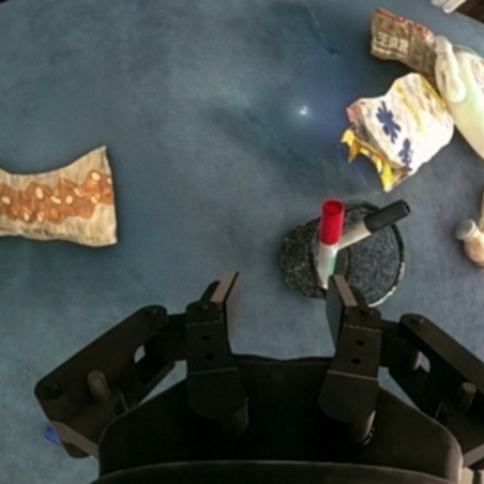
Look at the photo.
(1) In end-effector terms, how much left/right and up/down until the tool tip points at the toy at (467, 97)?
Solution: 24.3 cm to the right, then 17.3 cm up.
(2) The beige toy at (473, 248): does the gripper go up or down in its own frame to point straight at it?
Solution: Down.
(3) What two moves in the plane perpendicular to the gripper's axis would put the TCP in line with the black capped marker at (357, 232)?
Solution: 5.9 cm to the right, then 0.7 cm up.
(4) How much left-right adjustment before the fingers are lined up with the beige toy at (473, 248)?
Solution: 26.0 cm to the right.
